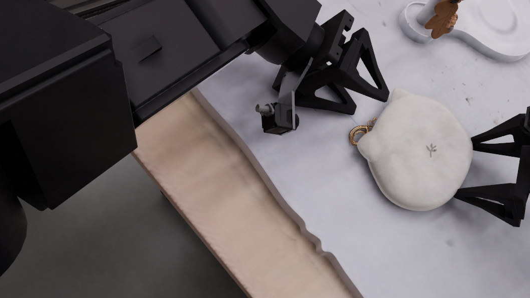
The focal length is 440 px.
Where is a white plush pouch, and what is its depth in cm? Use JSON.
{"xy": [418, 139], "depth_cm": 51.8}
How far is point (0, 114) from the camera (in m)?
0.218
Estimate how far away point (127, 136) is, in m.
0.311
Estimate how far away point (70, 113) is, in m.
0.256
